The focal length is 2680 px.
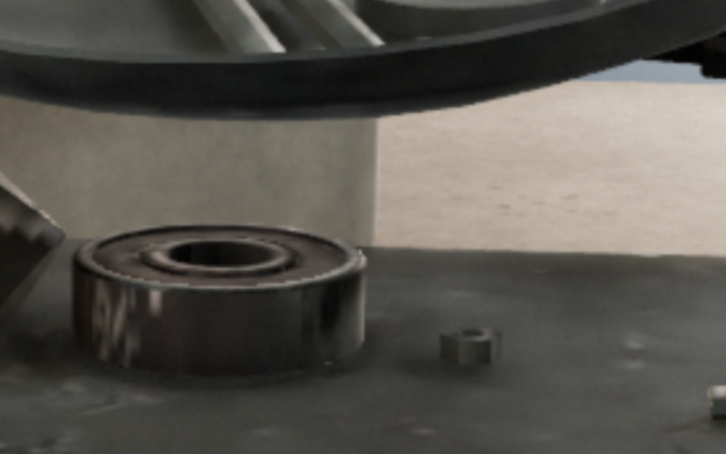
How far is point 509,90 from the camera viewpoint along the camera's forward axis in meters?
0.30

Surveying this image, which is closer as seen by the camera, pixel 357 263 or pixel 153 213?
pixel 357 263

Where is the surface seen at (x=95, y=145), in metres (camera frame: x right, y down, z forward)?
(-0.078, -0.024, 0.782)

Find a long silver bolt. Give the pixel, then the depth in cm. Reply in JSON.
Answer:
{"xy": [237, 32], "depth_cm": 32.1}

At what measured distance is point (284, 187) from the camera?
824 mm

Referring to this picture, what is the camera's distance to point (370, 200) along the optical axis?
2.783 feet

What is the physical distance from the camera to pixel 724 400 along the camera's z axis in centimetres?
39.1

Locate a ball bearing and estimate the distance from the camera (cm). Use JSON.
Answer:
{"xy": [200, 326], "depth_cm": 40.8}

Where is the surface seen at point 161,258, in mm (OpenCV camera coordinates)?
(-32, 5, 426)

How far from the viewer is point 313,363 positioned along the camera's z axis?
1.364ft

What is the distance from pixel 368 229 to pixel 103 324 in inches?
17.17

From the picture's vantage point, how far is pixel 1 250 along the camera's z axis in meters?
0.41

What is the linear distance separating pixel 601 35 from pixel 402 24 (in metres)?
0.04

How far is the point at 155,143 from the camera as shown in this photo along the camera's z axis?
79.4 centimetres

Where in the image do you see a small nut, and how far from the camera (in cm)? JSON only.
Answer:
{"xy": [454, 339], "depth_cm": 41.8}

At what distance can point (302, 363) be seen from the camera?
41.4 centimetres

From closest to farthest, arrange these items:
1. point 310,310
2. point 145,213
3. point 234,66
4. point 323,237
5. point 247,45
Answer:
point 234,66
point 247,45
point 310,310
point 323,237
point 145,213

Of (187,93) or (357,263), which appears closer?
(187,93)
